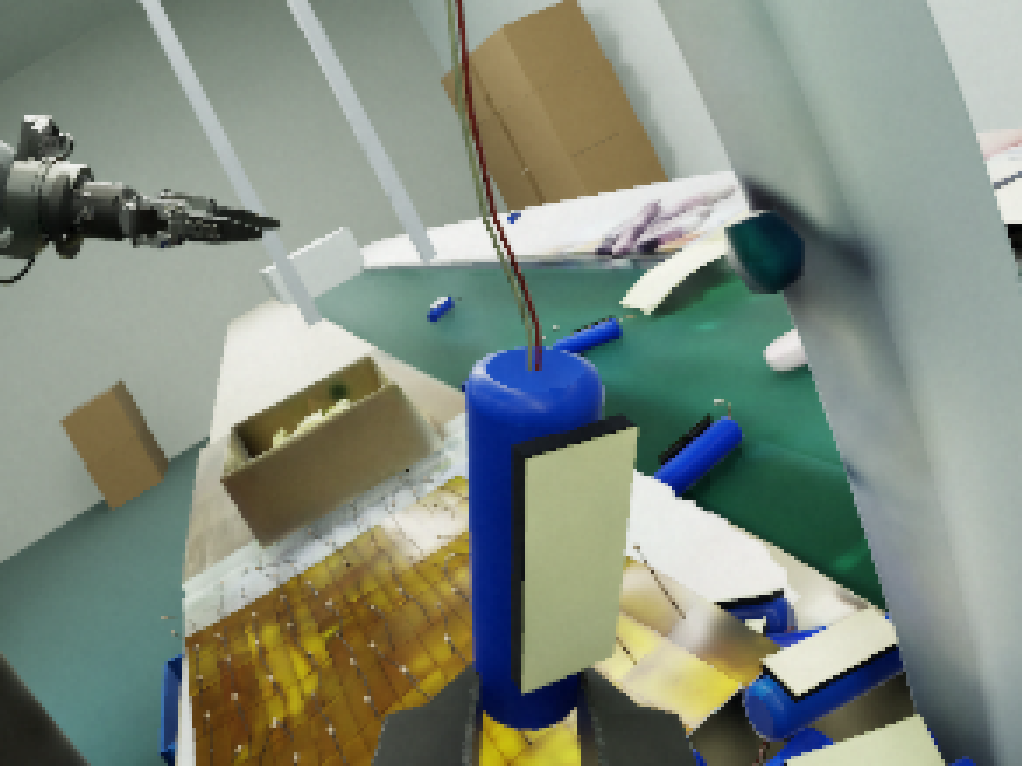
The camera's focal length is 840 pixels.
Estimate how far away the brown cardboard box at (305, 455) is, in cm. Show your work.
Real span ~ 15.8 cm
Edges: (231, 498), (408, 396)
Span in pixels = sqrt((408 - 231)**2 + (498 - 396)**2) = 204 px
Distance from the camera = focal length * real span / span in pixels = 840 * 15.8 / 204 = 65.1 cm
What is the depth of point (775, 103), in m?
0.142
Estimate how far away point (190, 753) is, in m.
0.400
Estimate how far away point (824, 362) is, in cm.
16.9
